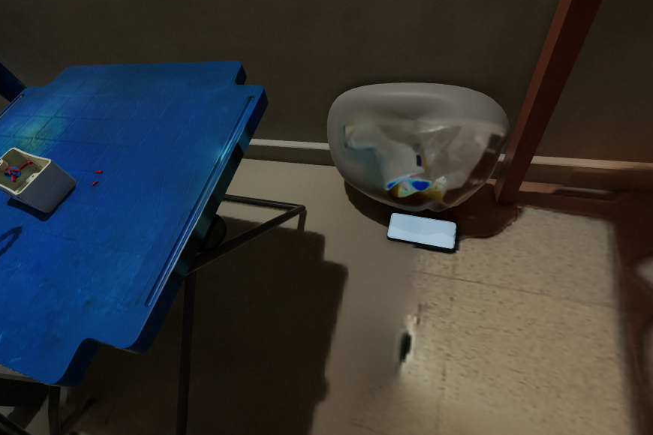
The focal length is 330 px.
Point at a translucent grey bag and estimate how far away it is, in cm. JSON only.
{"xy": [400, 161], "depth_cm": 69.5}
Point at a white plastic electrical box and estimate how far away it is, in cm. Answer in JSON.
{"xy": [48, 181], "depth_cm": 43.1}
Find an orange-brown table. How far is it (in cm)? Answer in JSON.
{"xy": [527, 137], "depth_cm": 65.6}
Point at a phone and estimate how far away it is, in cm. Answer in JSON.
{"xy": [434, 228], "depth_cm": 82.2}
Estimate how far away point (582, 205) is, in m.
0.790
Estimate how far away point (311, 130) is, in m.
0.942
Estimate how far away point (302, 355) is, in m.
0.733
